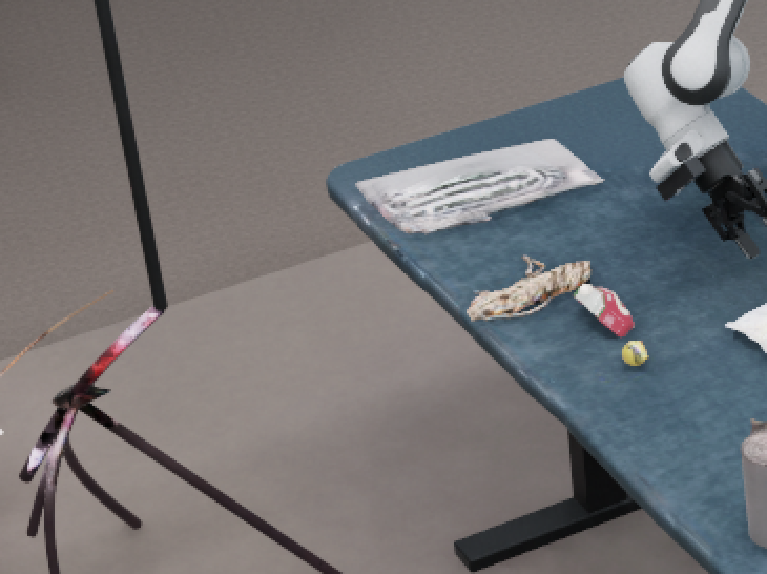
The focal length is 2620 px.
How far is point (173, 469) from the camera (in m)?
4.379
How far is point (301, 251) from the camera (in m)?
5.567
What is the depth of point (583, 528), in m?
4.697
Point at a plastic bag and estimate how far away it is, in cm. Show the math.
Location: (446, 207)
Edge pixels: (378, 210), (585, 164)
Size in the image = sqrt((585 - 378)**2 + (210 - 164)**2) = 212 px
Actual size ~ 35.0 cm
Distance from the camera = focal length * actual size / size in the image = 2620 * 35.0 / 212 = 432.5 cm
